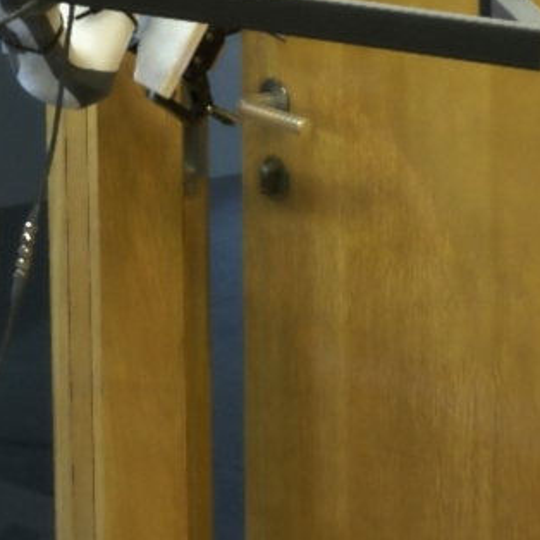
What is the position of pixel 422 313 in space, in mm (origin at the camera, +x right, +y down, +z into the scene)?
(151, 44, 3399)

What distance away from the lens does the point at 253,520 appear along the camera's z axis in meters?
3.68

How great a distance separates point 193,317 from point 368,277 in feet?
0.78

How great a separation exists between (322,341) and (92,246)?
0.26m

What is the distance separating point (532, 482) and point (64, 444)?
54.1 cm

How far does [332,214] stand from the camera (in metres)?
3.49

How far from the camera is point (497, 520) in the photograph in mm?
3350

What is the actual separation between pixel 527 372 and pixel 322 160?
13.97 inches

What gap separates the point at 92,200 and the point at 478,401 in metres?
0.45

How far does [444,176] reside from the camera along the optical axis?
10.961 ft

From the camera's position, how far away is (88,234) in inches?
137.34

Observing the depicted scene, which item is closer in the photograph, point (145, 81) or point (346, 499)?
point (145, 81)

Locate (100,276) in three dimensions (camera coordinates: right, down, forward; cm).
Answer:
(-17.3, 0.6, 348.5)

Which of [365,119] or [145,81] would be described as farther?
[365,119]

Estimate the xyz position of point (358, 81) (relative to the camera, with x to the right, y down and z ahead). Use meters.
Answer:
(0.089, -0.189, 3.429)

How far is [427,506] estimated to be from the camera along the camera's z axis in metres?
3.44

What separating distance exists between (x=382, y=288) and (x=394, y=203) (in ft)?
0.30

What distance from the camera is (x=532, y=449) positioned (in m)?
3.29

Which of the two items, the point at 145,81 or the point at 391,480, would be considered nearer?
the point at 145,81

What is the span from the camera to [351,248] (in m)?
3.48

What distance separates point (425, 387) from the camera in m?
3.41
